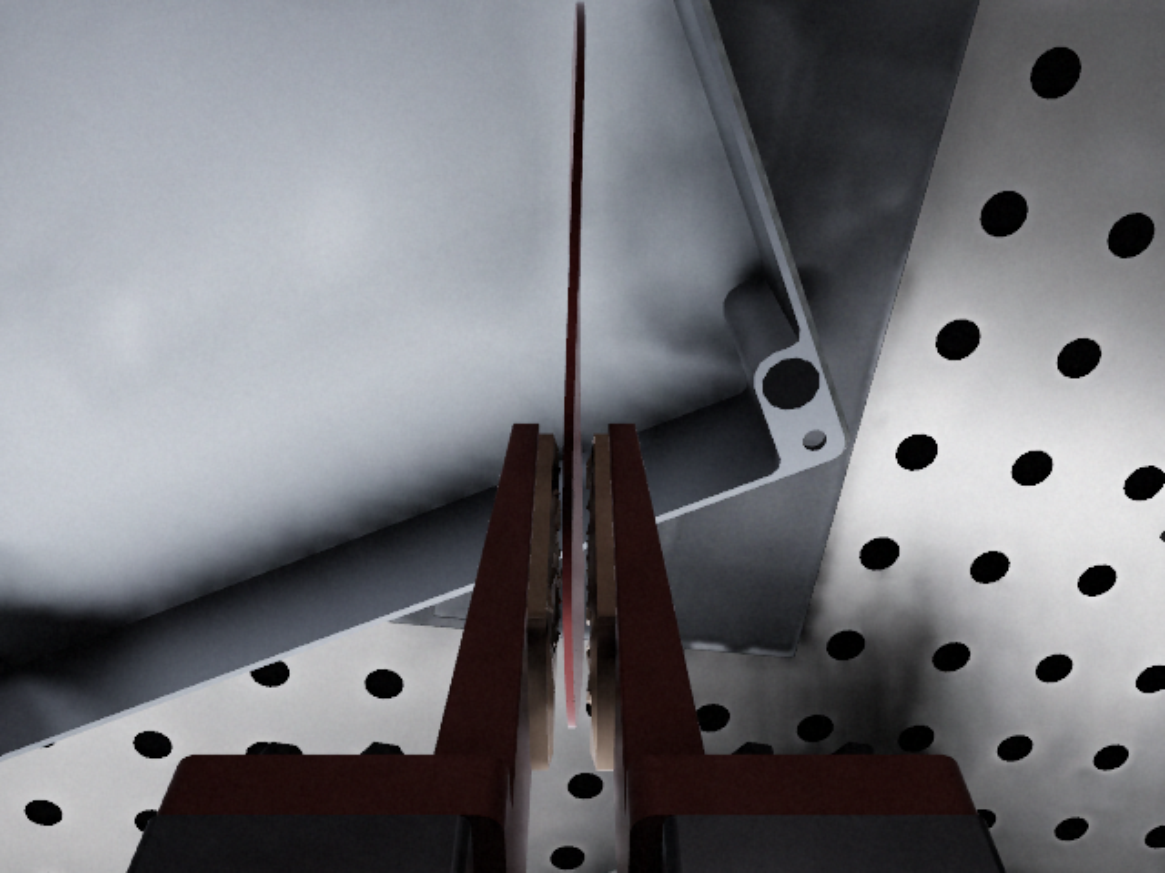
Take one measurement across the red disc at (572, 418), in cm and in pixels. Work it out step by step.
Physical size ~ 11.8 cm
Edges: (572, 727), (574, 20)
Size in the image = sqrt((574 - 572)**2 + (727 - 20)**2) = 707 px
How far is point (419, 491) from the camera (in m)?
0.291
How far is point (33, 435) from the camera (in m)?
0.277
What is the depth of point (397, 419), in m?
0.280
